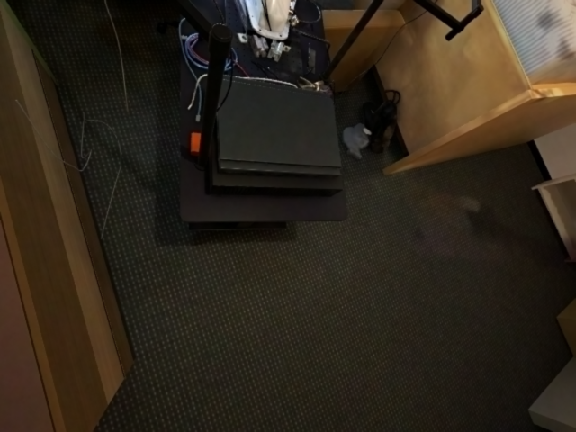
The range from the camera to the black computer @ (248,131) is 0.77 m.
From the camera's viewpoint, the closer of point (378,328) and point (211,230) is point (211,230).
The depth of point (191,251) is 1.44 m.
Point (138,103) is at a depth of 1.51 m.
Between the black computer @ (248,131) and point (154,65), the distance is 1.26 m.
